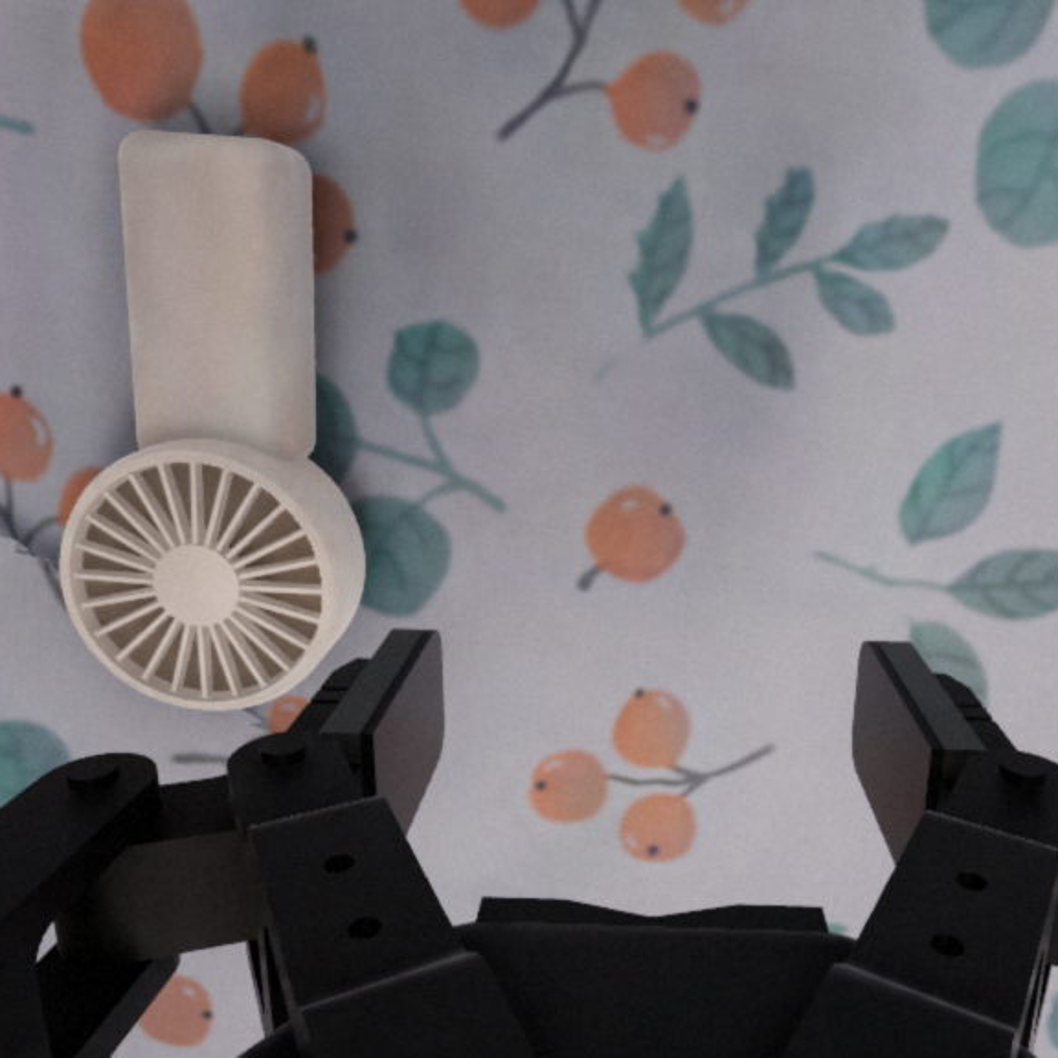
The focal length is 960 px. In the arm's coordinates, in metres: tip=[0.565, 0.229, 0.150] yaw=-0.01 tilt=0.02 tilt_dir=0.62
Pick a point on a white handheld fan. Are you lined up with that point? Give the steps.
White handheld fan: at (221, 502)
Where the gripper would land: (642, 535)
Error right in the image ≈ -0.091 m
Error up in the image ≈ 0.014 m
Image right, in the arm's axes = (cos(yaw), sin(yaw)) = (cos(-0.01), sin(-0.01)) = (1.000, -0.010)
Image up, in the arm's axes = (-sin(yaw), cos(yaw)) = (0.010, 1.000)
Move = error right × image right + error up × image up = -0.091 × (1.000, -0.010) + 0.014 × (0.010, 1.000) = (-0.091, 0.015) m
Target = tip + move = (0.565, 0.229) + (-0.091, 0.015) = (0.474, 0.244) m
Distance to move = √((-0.091)² + 0.015²) = 0.092 m
Lined up (within 0.02 m)? 0.092 ≥ 0.02, so no
